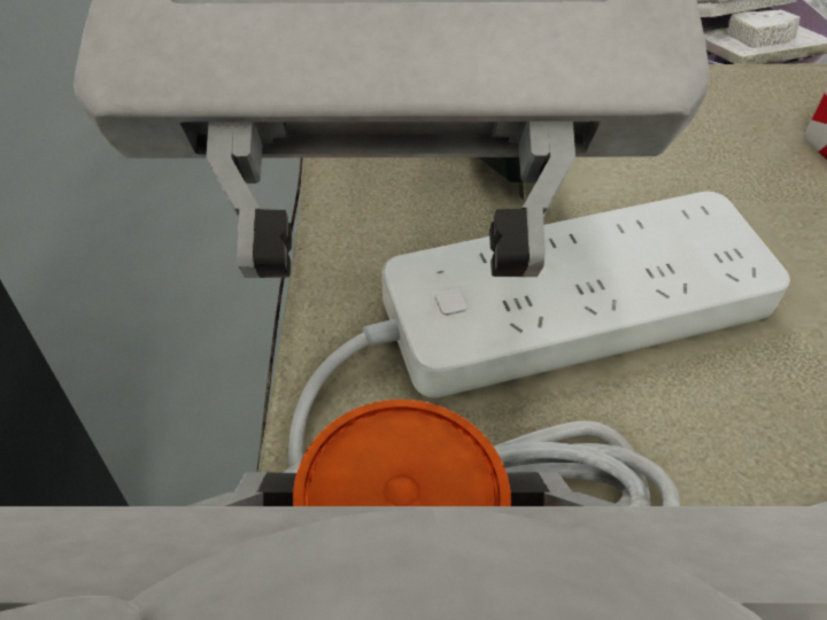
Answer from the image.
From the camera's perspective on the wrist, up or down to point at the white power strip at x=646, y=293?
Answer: up
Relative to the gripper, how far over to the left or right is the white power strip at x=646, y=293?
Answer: 13.8 cm to the right
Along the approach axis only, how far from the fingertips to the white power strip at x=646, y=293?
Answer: about 24.4 cm
